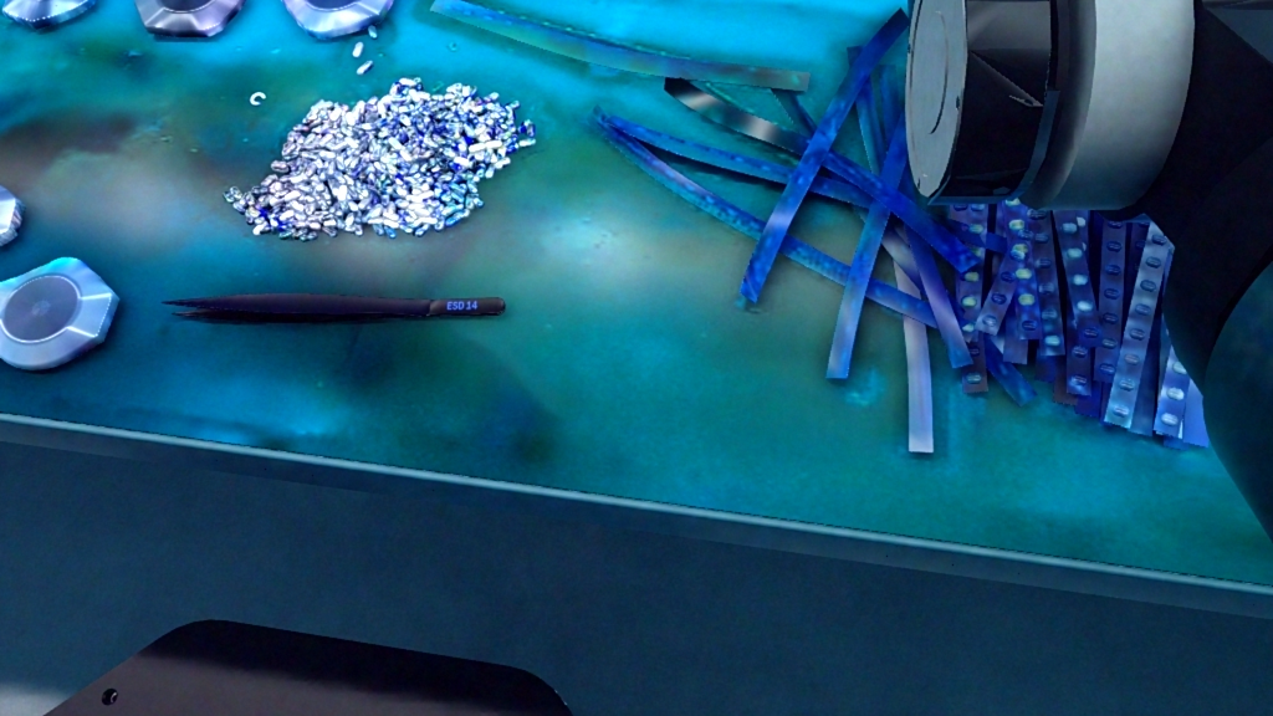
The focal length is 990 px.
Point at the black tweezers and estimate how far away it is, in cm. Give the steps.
Location: (259, 305)
Endpoints: (207, 308), (505, 308)
Apparent size = 505 − 207 = 298 px
Physical size ≈ 12.1 cm
Distance from the camera = focal length × physical size ÷ apparent size = 990 × 12.1 ÷ 298 = 40.2 cm
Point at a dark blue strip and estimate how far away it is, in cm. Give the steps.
Location: (995, 362)
Endpoints: (984, 349), (1029, 401)
Apparent size = √((1029 − 984)² + (401 − 349)²) = 69 px
Physical size ≈ 2.6 cm
Distance from the camera = focal length × physical size ÷ apparent size = 990 × 2.6 ÷ 69 = 37.3 cm
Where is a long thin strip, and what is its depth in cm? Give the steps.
Location: (507, 27)
Endpoints: (440, 14), (807, 90)
Apparent size = √((807 − 440)² + (90 − 14)²) = 375 px
Physical size ≈ 18.1 cm
Distance from the camera = focal length × physical size ÷ apparent size = 990 × 18.1 ÷ 375 = 47.8 cm
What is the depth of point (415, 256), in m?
0.42
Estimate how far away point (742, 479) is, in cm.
37.1
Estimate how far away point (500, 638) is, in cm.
110.1
